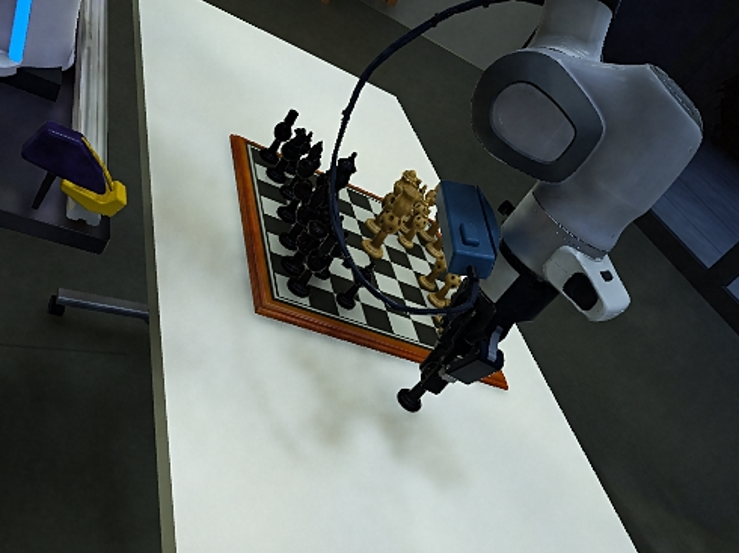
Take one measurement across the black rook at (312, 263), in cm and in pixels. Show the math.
True size ~ 8.4 cm
Endpoints: (294, 295), (331, 233)
Size in pixels = sqrt((331 - 294)**2 + (295 - 233)**2) = 72 px
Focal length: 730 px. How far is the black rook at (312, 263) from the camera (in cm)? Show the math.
Depth = focal length * true size / size in pixels = 730 * 8.4 / 72 = 85.2 cm
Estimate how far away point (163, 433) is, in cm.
62.1
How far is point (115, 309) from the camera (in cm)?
163.8
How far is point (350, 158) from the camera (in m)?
0.90
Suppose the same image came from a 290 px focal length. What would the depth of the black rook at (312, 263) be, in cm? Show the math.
Depth = focal length * true size / size in pixels = 290 * 8.4 / 72 = 33.8 cm
